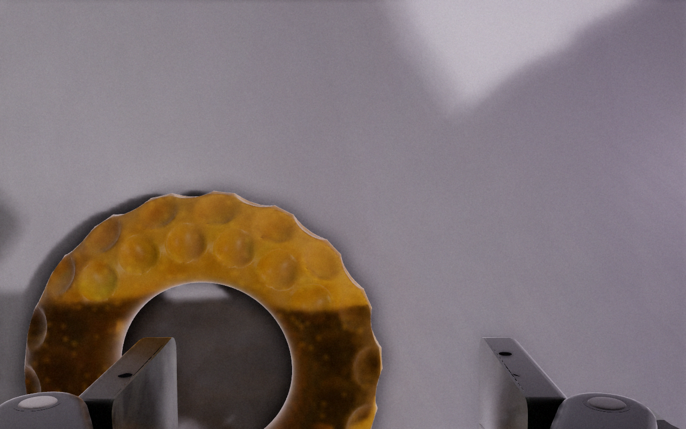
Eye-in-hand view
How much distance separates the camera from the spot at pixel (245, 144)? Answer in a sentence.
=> From the lens, the spot at pixel (245, 144) is about 0.183 metres away.
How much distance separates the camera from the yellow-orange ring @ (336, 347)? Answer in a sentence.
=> From the lens, the yellow-orange ring @ (336, 347) is about 0.165 metres away.
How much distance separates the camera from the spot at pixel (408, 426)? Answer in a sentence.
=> From the lens, the spot at pixel (408, 426) is about 0.188 metres away.
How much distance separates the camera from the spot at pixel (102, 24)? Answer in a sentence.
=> From the lens, the spot at pixel (102, 24) is about 0.181 metres away.
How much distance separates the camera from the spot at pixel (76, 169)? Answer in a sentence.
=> From the lens, the spot at pixel (76, 169) is about 0.183 metres away.
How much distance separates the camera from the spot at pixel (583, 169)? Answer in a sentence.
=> From the lens, the spot at pixel (583, 169) is about 0.184 metres away.
